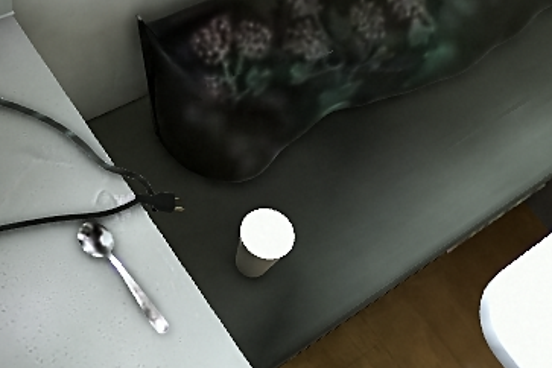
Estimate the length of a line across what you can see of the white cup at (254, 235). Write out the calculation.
Real span: about 8.7 cm
Endpoints: (241, 223), (278, 259)
Apparent span = sqrt((278 - 241)^2 + (259 - 223)^2) = 52 px
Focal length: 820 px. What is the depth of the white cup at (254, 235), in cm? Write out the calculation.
Depth = focal length * real span / apparent span = 820 * 8.7 / 52 = 137.2 cm
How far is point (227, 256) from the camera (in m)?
1.41
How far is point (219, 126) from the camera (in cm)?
138.1
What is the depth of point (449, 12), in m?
1.58
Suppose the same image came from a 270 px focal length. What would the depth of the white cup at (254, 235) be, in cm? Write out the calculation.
Depth = focal length * real span / apparent span = 270 * 8.7 / 52 = 45.2 cm
